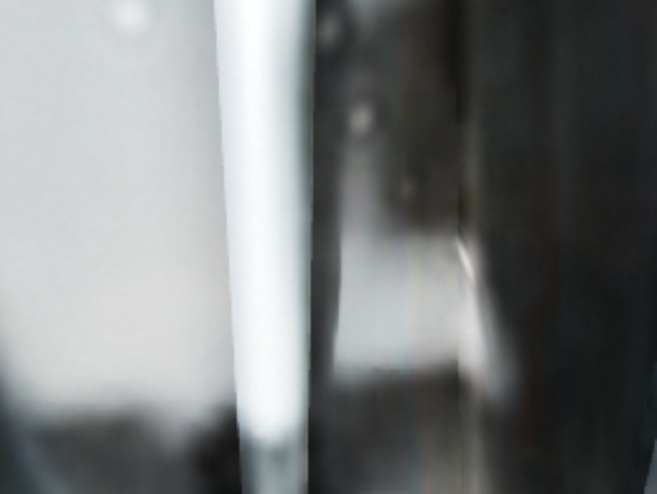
Can you tell how far pixel (77, 194) is from the camera? Roughly is fine.
7 centimeters
Can you tell how far pixel (367, 164) is from the camera? Roughly is fine.
8 centimeters
Can you tell how far pixel (266, 360) is from the camera? Roughly is fine.
8 centimeters
